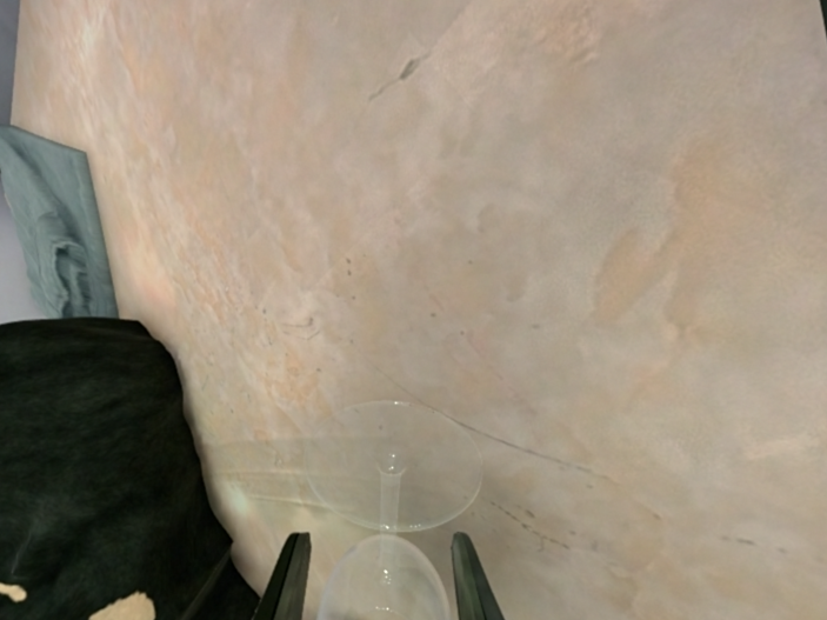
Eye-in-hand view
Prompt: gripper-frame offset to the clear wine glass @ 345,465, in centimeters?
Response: Left 1.3 cm, up 2.7 cm, forward 1.5 cm.

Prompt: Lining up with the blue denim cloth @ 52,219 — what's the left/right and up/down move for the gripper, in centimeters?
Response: Left 32.9 cm, up 13.2 cm.

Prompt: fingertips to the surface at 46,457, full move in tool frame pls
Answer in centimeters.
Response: Left 22.9 cm, down 3.4 cm, forward 8.6 cm.

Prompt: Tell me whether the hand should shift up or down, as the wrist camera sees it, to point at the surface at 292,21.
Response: Up.

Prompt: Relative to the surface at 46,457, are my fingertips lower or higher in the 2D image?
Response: Lower.

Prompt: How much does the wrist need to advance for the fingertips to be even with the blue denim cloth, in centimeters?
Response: 22.9 cm.

